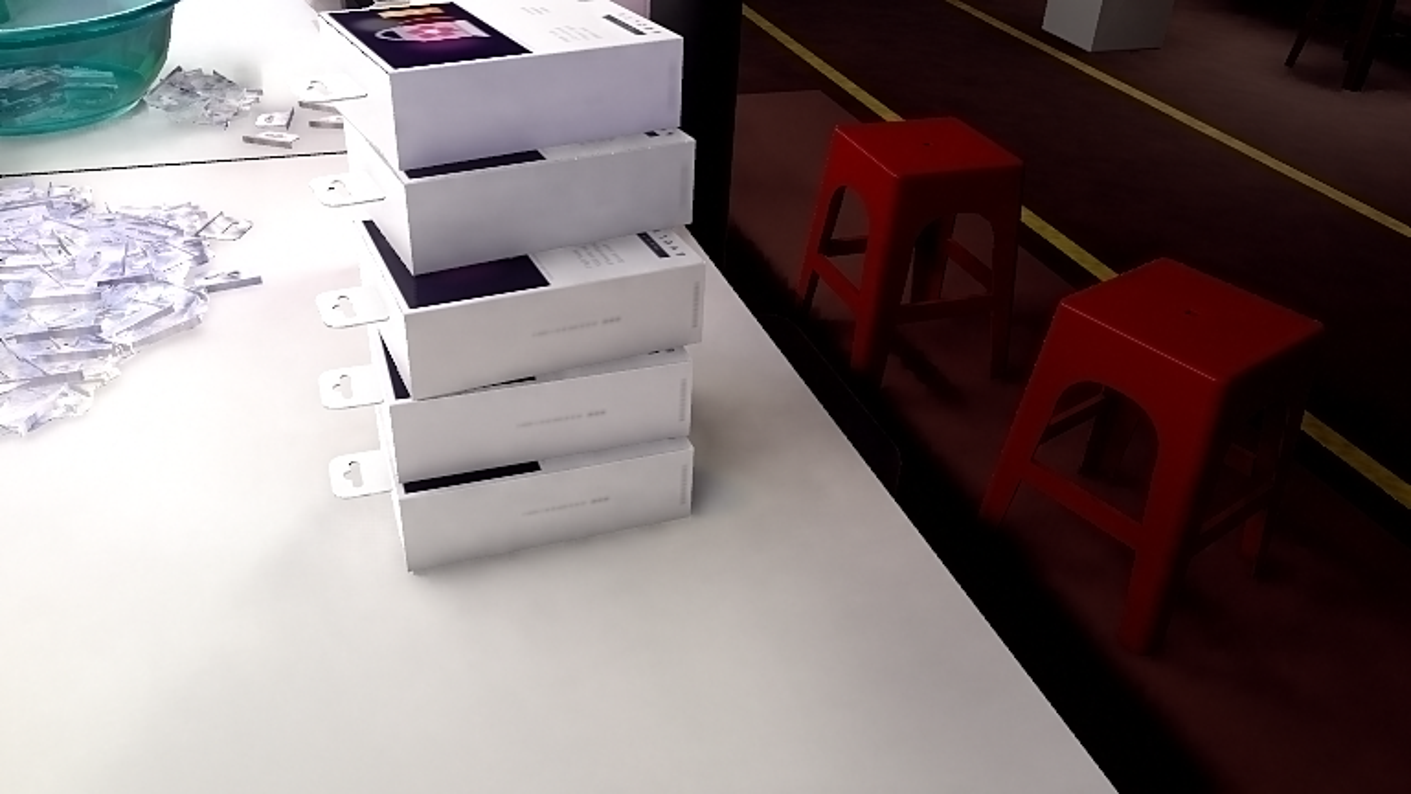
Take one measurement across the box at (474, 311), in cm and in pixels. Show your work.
True size ~ 20.3 cm
Edge pixels: (317, 306), (703, 320)
Size in pixels = sqrt((703 - 317)**2 + (320 - 306)**2) = 386 px
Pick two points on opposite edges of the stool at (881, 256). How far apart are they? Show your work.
True size ~ 42.2 cm
Edge pixels: (806, 249), (1015, 269)
Size in pixels = sqrt((1015 - 806)**2 + (269 - 249)**2) = 210 px
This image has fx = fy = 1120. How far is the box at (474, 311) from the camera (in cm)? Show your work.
Depth = focal length * true size / size in pixels = 1120 * 20.3 / 386 = 58.9 cm
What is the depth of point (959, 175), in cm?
204.5
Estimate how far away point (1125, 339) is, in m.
1.55
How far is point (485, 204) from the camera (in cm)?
57.2
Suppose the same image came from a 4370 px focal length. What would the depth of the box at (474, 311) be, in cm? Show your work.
Depth = focal length * true size / size in pixels = 4370 * 20.3 / 386 = 229.8 cm
